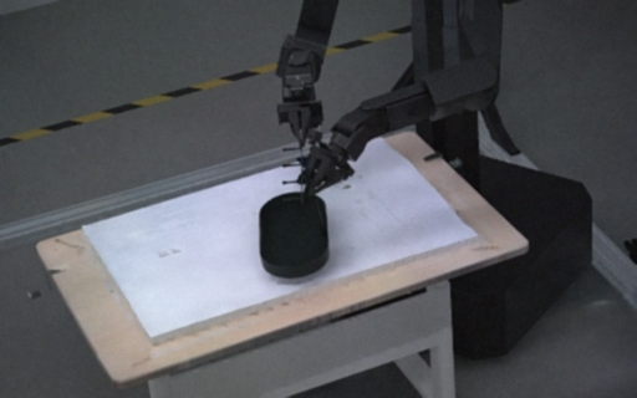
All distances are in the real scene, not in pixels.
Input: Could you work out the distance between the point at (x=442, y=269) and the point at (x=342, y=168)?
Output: 0.32 metres
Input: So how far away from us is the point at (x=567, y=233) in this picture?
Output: 4.82 metres
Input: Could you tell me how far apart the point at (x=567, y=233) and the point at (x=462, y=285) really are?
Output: 0.39 metres
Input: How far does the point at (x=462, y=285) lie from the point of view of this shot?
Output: 4.60 metres
